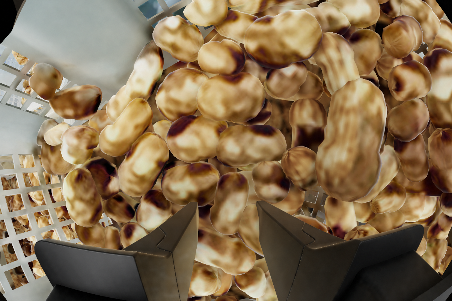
What is the distance that the fingertips are from point (243,119)? A rough figure will do.
=> 5 cm.
How would the gripper need to translate, in its own coordinates, for its tips to touch point (20,202)? A rough figure will do.
=> 33 cm to the left / 8 cm down / 13 cm forward.
distance from camera to point (318,203)? A rough figure will do.
=> 15 cm.
Should the end effector go left or right so it's aligned with point (318,203)?
=> Right.
